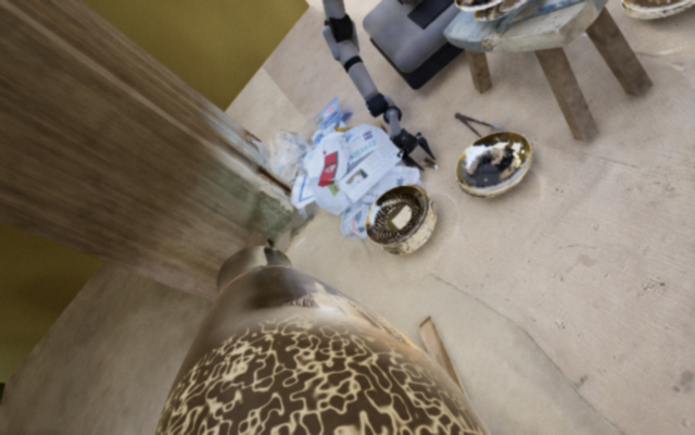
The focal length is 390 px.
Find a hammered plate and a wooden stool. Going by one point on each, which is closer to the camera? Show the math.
Hammered plate: at (395, 211), depth ≈ 120.3 cm
Wooden stool: at (629, 75), depth ≈ 93.8 cm
Compare the depths: 93.8 < 120.3
Closer: wooden stool
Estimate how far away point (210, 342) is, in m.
0.741
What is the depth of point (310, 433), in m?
0.490
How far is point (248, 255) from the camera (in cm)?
128.3
